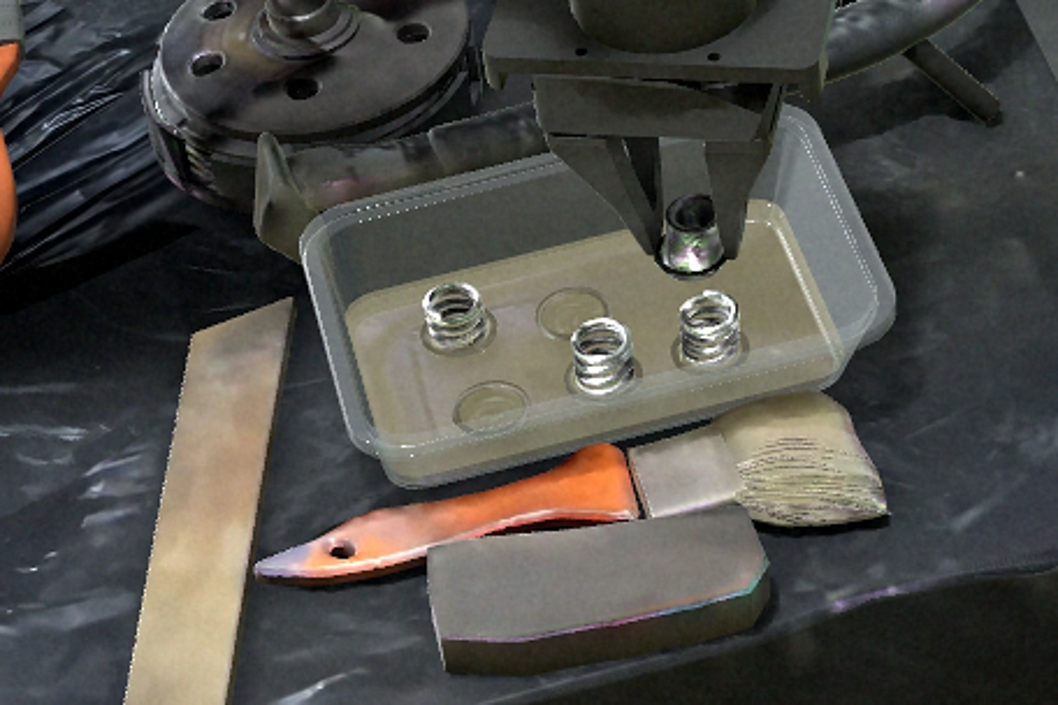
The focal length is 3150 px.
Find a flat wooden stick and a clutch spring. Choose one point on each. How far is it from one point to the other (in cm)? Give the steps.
Flat wooden stick: at (191, 511), depth ≈ 96.5 cm
Clutch spring: at (432, 307), depth ≈ 101.1 cm
Offset across the image ≈ 9.4 cm
Depth offset = 101.1 − 96.5 = 4.6 cm
Distance = √(offset across the image² + depth offset²) = √(9.4² + 4.6²) = 10.5 cm
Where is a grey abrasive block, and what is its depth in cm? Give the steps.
Position in the image: (680, 567)
Opposite edges: (431, 615), (767, 572)
Size in pixels = √((767 − 431)² + (615 − 572)²) = 339 px
Real size ≈ 9.8 cm
Distance from the camera = focal length × real size ÷ size in pixels = 3150 × 9.8 ÷ 339 = 91.1 cm
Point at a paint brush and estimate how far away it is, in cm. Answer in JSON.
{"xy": [799, 455], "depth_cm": 95.3}
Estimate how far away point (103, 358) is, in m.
1.03
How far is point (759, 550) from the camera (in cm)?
91.8
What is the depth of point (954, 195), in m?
1.05
